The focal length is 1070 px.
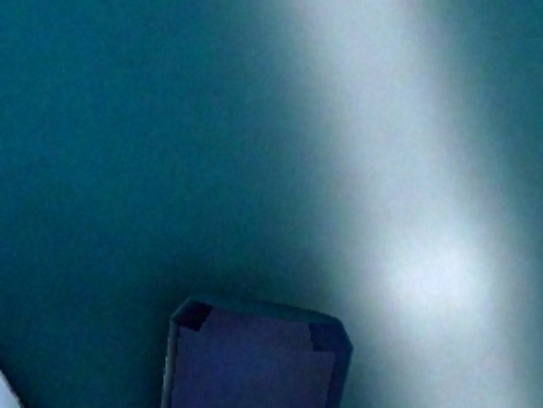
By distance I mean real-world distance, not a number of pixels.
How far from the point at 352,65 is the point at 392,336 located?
0.036 m

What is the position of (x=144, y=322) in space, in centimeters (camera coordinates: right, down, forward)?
(-1.7, 1.6, 14.4)

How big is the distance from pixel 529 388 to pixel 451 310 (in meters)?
0.014

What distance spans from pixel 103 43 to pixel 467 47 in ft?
0.156

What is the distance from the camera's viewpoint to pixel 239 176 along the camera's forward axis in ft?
0.470

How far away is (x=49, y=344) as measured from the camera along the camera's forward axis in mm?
145

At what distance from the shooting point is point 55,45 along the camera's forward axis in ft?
0.474

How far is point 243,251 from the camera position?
14.3 centimetres

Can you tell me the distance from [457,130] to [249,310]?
0.123ft

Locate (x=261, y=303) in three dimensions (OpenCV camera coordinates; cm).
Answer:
(-0.1, 1.3, 13.6)

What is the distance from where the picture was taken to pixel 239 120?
0.470ft

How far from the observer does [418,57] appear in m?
0.142

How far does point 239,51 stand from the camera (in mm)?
143

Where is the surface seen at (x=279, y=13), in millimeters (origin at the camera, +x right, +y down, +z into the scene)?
(1, -25, 143)

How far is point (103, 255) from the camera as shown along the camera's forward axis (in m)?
0.144

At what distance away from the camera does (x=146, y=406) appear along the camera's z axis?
0.144 metres
